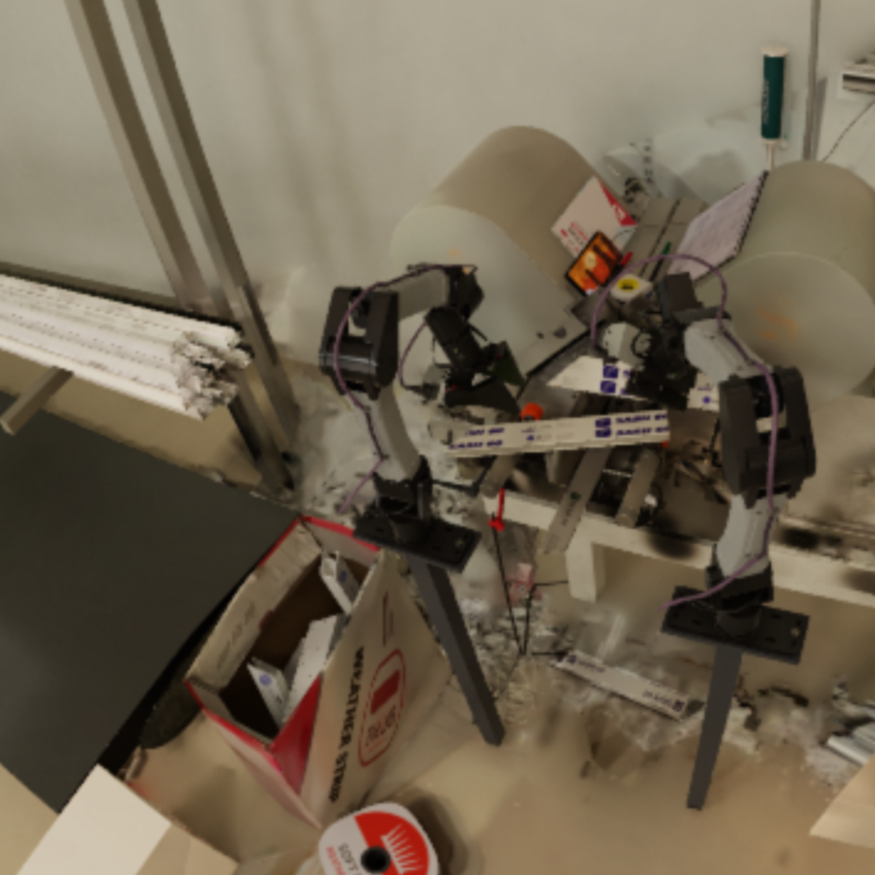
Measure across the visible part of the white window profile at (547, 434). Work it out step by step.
True size ~ 37.4 cm
Edge pixels: (452, 443), (667, 425)
Size in pixels = sqrt((667 - 452)**2 + (443 - 425)**2) = 216 px
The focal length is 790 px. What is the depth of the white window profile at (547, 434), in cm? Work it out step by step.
Depth = focal length * true size / size in pixels = 790 * 37.4 / 216 = 136.8 cm
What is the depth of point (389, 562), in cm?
174.6
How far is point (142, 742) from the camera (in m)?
1.819
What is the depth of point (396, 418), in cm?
111.7
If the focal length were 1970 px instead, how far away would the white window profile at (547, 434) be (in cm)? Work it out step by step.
Depth = focal length * true size / size in pixels = 1970 * 37.4 / 216 = 341.1 cm
